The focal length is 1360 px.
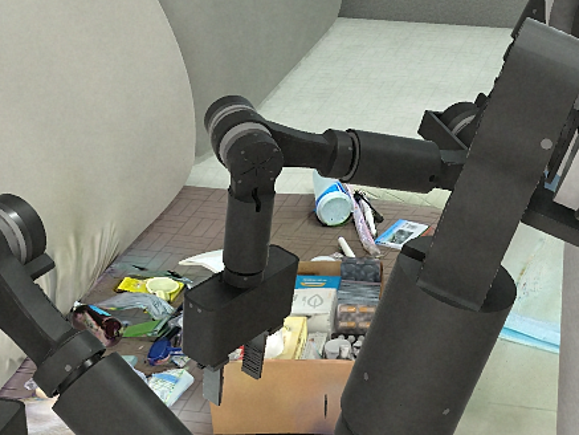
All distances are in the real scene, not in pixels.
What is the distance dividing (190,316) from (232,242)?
8.9 centimetres

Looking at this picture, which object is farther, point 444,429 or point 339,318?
point 339,318

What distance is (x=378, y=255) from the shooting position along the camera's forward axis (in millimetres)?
2117

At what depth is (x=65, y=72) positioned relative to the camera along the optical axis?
1.955 m

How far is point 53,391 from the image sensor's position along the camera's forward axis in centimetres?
97.2

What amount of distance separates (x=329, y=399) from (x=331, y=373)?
3.9cm

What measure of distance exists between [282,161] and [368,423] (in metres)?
0.527

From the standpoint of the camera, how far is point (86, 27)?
6.706 ft

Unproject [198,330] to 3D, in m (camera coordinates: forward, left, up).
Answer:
(1.431, 0.094, -0.117)

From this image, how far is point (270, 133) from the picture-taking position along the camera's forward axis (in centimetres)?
141.5

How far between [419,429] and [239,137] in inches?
22.04

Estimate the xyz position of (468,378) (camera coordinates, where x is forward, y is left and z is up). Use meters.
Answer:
(0.882, -0.116, -0.105)

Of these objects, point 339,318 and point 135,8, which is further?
point 135,8

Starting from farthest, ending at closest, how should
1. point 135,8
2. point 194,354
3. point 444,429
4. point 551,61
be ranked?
point 135,8
point 194,354
point 444,429
point 551,61

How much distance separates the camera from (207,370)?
1503 mm

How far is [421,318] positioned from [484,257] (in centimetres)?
5.6

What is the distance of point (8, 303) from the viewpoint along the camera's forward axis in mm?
986

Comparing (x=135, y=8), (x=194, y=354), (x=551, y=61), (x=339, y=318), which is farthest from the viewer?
(x=135, y=8)

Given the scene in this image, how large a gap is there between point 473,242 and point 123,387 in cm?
28.0

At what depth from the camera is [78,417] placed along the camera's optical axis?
95.8cm

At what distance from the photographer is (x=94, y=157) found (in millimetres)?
1964

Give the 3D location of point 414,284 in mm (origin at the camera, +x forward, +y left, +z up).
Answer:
(852, -78, -42)

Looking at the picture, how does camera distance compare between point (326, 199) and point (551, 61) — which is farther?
point (326, 199)
